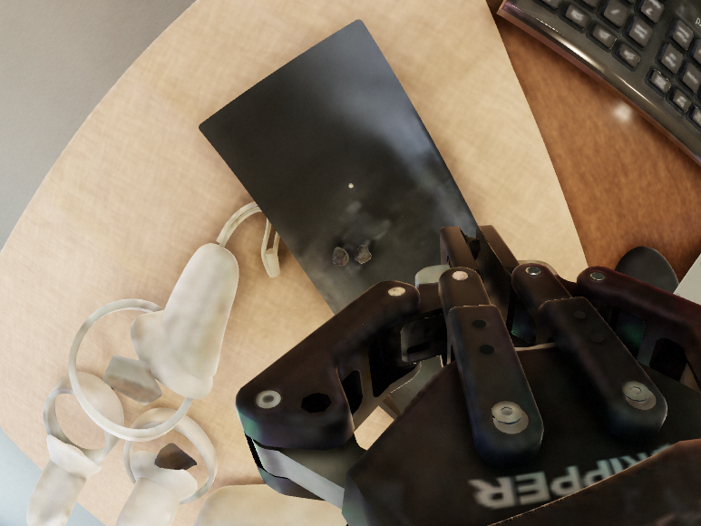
Q1. Could you check which is nearer to the camera, the spot at pixel [152, 316] or the white vr controller at [151, 482]?
1: the white vr controller at [151, 482] 2: the spot at pixel [152, 316]
A1. 2

Q2. Okay, how far behind the spot at pixel [420, 85] does the spot at pixel [229, 340] sit?
1: 14 cm 2: 8 cm
A2. 2

Q3. Depth estimate for the spot at pixel [109, 24], please.
1: 44 cm 2: 200 cm 3: 21 cm 4: 94 cm
A3. 4

Q4. what depth is the spot at pixel [92, 358] at
1: 10 cm 2: 15 cm 3: 35 cm 4: 23 cm
A4. 3

Q5. Need depth of the spot at pixel [56, 521] from the camera.
1: 28 cm 2: 56 cm 3: 14 cm
A5. 1

Q6. What's the depth of the spot at pixel [559, 98] in this frame?
1: 8 cm 2: 14 cm 3: 24 cm
A6. 3

